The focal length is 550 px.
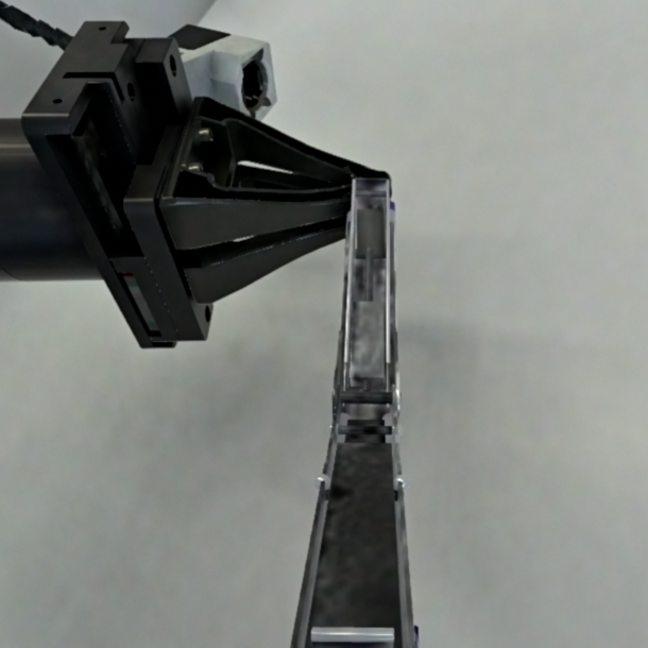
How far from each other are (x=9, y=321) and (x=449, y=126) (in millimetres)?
452

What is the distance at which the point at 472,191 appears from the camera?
0.275 metres

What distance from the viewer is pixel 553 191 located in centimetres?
24.4

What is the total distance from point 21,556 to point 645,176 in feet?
1.258

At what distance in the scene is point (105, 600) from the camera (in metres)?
0.274

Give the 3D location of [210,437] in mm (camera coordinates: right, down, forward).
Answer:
(-58, 59, 293)

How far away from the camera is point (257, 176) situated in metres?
0.224

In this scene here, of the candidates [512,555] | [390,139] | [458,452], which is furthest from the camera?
[390,139]

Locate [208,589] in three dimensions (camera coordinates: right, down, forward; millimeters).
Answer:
(-49, 115, 240)

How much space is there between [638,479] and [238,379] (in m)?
0.204

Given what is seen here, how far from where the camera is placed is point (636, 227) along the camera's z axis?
20.9 centimetres

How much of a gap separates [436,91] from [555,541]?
0.904 ft

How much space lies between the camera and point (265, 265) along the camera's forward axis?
0.201m

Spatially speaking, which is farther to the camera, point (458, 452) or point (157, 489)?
point (157, 489)

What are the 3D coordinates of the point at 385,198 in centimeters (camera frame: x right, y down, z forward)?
(2.1, -4.2, 18.3)

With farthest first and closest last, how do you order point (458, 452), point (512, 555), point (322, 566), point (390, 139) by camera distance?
point (390, 139) > point (458, 452) > point (512, 555) > point (322, 566)

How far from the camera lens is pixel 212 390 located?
313 mm

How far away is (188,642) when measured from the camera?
0.761 ft

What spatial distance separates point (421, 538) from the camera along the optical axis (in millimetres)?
195

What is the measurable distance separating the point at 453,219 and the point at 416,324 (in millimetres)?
61

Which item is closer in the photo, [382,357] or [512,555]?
[382,357]

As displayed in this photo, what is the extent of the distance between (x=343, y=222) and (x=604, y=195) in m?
0.117

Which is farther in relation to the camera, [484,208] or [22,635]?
[22,635]
